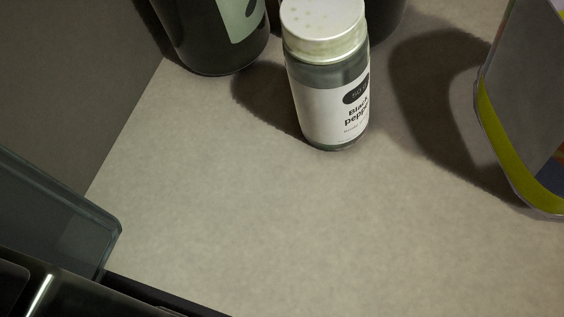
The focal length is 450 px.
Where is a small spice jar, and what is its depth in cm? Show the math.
Location: (331, 91)
Edges: (289, 79), (369, 71)
Size in the image = √((369 − 289)² + (79 − 71)²) = 80 px
Physical size ≈ 4.3 cm
Depth = focal length × physical size / size in the image = 450 × 4.3 / 80 = 24.2 cm
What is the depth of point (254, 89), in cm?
32.2
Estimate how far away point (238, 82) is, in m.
0.328
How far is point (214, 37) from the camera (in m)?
0.294
